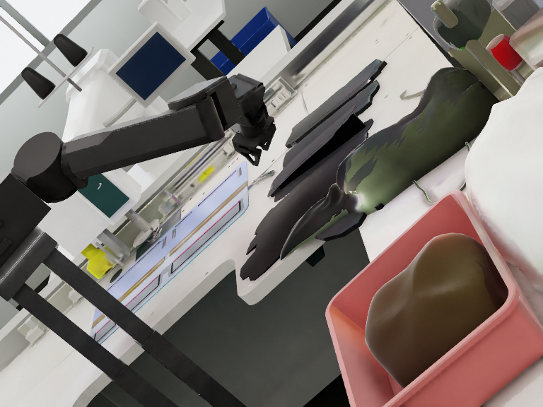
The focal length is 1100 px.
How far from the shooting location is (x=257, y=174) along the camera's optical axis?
2976mm

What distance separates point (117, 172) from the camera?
3.225 m

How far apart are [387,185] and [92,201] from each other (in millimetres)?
1243

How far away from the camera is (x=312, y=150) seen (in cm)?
267.7

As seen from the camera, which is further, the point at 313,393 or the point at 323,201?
the point at 313,393

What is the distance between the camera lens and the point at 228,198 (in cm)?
300.7

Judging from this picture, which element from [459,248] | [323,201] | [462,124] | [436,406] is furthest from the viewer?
[323,201]

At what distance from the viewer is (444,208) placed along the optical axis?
1783 mm

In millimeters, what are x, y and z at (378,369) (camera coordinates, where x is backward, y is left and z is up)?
(-1740, -169, -262)

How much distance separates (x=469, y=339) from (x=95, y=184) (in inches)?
74.81

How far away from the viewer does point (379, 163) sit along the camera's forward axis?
2.193 m

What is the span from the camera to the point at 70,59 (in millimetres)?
3658

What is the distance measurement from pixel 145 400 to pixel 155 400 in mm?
22

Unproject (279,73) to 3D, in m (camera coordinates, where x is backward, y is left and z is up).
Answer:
(-3.241, -0.024, 0.381)

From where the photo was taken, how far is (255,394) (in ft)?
11.359

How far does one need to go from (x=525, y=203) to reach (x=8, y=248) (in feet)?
4.004

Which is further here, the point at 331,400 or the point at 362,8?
the point at 331,400

